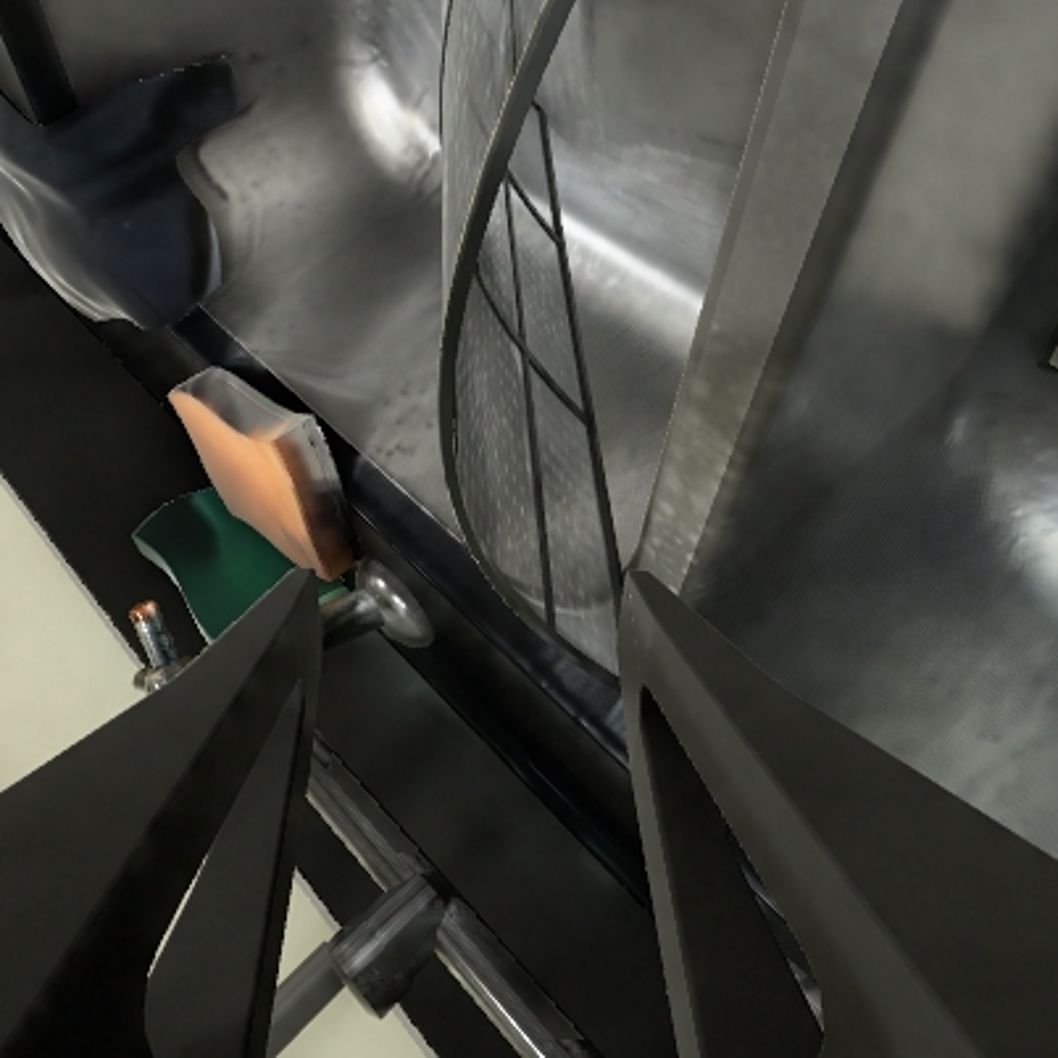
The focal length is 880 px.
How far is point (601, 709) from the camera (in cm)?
31.8
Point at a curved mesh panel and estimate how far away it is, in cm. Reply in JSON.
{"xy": [496, 17], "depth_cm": 12.9}
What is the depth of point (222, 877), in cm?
9.5
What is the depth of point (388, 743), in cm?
41.9
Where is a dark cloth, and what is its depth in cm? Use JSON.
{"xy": [96, 238], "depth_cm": 44.4}
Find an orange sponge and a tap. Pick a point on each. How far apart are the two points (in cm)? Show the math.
Orange sponge: pixel (306, 509), depth ≈ 36.4 cm
Tap: pixel (380, 967), depth ≈ 27.7 cm
Gap in the image plane ≈ 14.1 cm
Depth gap = 36.4 − 27.7 = 8.7 cm
Distance = √(gap in the image plane² + depth gap²) = √(14.1² + 8.7²) = 16.6 cm
